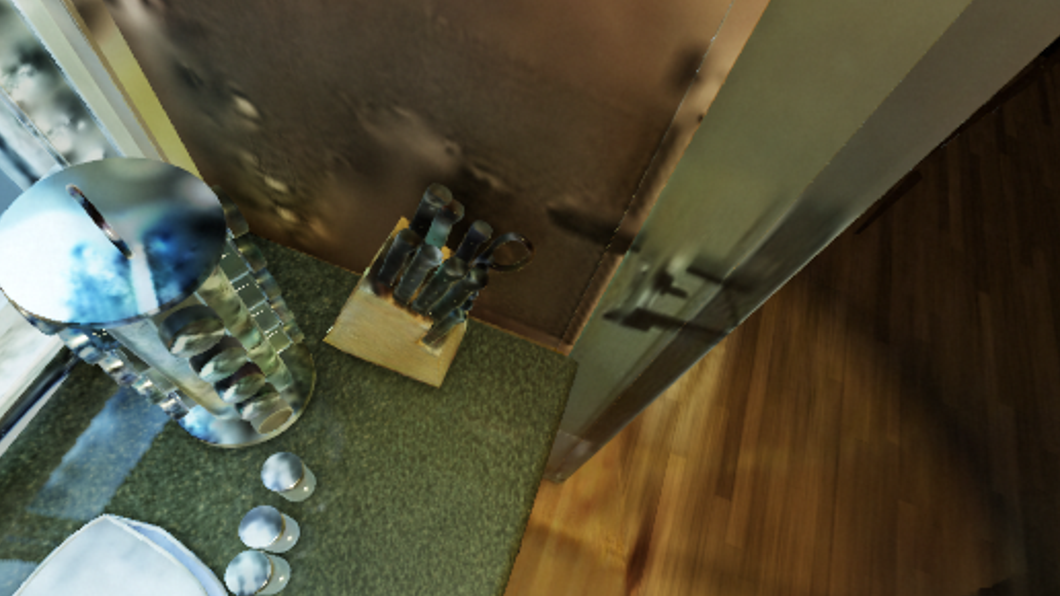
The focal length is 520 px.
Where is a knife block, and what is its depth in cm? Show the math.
Position in the image: (391, 307)
Opposite edges: (376, 256), (466, 316)
Apparent size = sqrt((466 - 376)^2 + (316 - 256)^2) = 108 px
Physical size ≈ 12.3 cm
Distance from the camera = focal length * physical size / apparent size = 520 * 12.3 / 108 = 59.2 cm
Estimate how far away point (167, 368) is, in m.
0.502
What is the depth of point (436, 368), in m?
0.684
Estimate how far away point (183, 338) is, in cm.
41.4
